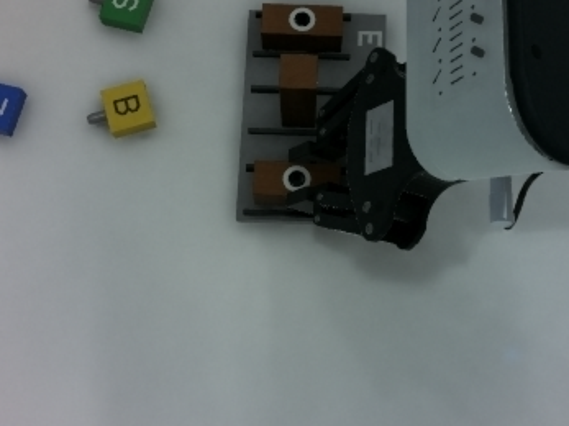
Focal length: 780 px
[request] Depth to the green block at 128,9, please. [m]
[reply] 0.446 m
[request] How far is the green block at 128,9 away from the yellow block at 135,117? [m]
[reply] 0.066 m
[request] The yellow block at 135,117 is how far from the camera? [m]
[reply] 0.426 m
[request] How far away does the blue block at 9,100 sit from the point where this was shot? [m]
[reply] 0.431 m
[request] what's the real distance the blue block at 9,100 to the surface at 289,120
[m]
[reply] 0.153 m
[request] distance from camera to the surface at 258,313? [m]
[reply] 0.403 m
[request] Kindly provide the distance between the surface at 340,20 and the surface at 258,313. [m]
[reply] 0.163 m
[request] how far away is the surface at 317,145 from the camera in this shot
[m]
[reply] 0.383 m
